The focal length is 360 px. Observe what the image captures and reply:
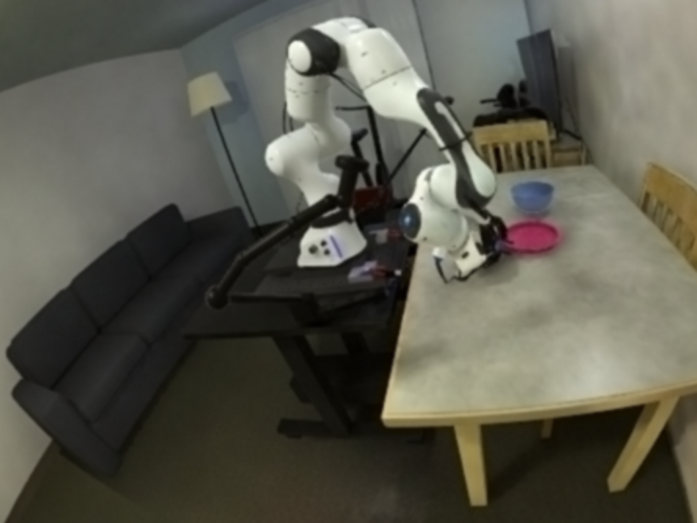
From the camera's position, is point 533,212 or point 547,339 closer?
point 547,339

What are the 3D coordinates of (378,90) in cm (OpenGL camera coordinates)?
(4.7, 32.2, -61.4)

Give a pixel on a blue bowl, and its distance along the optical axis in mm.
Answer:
[541,190], 1070 mm

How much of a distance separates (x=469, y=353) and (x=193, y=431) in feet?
5.573

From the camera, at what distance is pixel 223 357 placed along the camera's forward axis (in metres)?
2.202

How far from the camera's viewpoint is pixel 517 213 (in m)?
1.068

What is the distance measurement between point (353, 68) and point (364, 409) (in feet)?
4.499

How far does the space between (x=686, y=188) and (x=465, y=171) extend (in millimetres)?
715

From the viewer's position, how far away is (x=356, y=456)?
1.306 metres

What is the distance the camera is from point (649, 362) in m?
0.448

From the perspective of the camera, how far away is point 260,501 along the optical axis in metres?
1.225

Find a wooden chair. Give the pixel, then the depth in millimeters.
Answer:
[506,130], 1727 millimeters

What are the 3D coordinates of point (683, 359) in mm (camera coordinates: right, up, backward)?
(594, -169, -414)

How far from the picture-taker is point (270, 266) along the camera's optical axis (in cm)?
116.5

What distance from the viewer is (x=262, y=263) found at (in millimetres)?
1389

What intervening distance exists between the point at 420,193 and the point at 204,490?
158.7cm

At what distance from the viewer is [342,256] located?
102.9cm

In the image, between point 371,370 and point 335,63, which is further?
point 371,370

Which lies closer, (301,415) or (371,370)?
(371,370)
